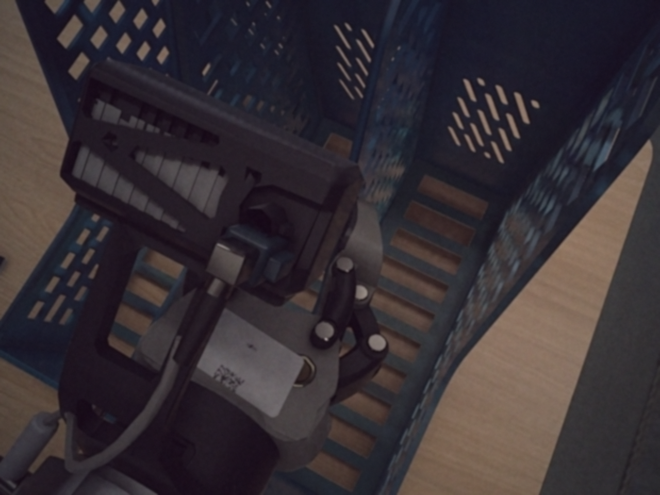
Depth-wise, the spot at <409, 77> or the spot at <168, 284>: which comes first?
spot at <409, 77>
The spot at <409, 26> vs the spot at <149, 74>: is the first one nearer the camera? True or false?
false
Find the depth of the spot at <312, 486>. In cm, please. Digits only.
37
